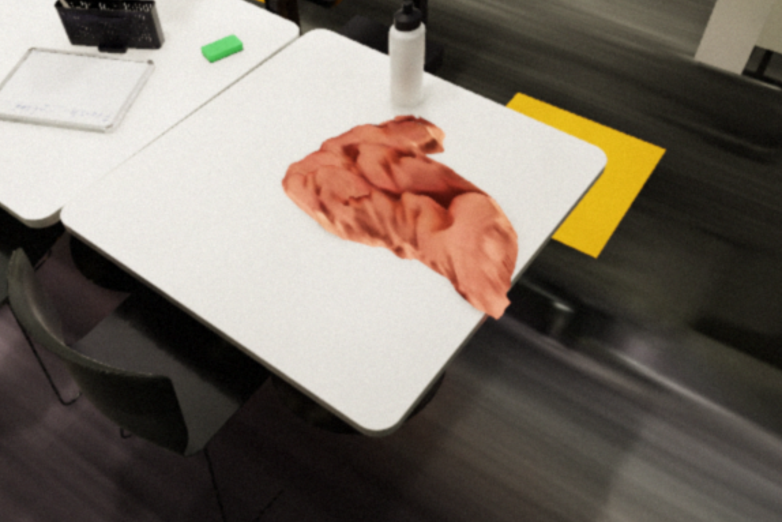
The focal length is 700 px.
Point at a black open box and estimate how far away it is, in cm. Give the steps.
Pixel: (109, 38)
Edge pixels: (61, 22), (161, 27)
Apparent size = sqrt((161 - 61)^2 + (27 - 22)^2) = 100 px
Real size ≈ 26.3 cm
Depth = focal length * real size / apparent size = 700 * 26.3 / 100 = 184.1 cm
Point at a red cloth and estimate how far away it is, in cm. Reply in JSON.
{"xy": [458, 226], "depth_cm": 145.5}
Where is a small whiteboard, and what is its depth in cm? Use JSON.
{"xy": [76, 104], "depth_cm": 174.3}
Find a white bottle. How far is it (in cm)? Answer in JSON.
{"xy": [408, 87], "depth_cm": 169.4}
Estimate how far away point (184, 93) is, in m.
1.78
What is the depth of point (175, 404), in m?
1.32
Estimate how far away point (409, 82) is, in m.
1.68
